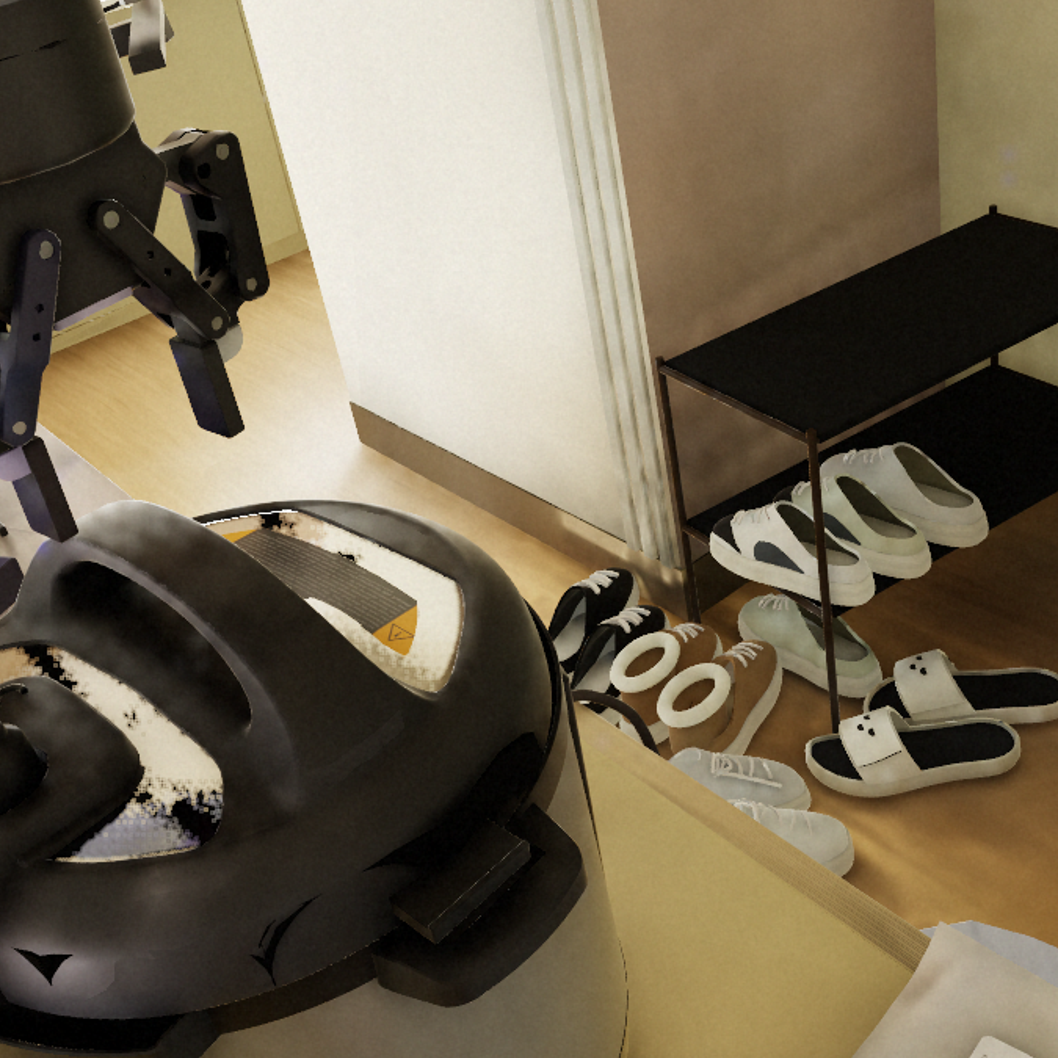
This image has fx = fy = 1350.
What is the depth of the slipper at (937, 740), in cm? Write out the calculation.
Real size ≈ 27.3 cm
Edges: (807, 766), (1010, 727)
Size in pixels = √((1010 − 807)² + (766 − 727)²) = 207 px
Depth = focal length × real size ÷ size in pixels = 1350 × 27.3 ÷ 207 = 178.0 cm
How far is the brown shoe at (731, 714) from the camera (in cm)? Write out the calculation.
Real size ≈ 13.2 cm
Edges: (705, 663), (747, 746)
Size in pixels = √((747 − 705)² + (746 − 663)²) = 93 px
Depth = focal length × real size ÷ size in pixels = 1350 × 13.2 ÷ 93 = 191.6 cm
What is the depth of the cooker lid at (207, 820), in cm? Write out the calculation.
Real size ≈ 17.1 cm
Edges: (174, 511), (227, 1002)
Size in pixels = √((227 − 174)² + (1002 − 511)²) = 494 px
Depth = focal length × real size ÷ size in pixels = 1350 × 17.1 ÷ 494 = 46.7 cm
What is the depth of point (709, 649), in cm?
199.8
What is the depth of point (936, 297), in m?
1.872
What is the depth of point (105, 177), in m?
0.429
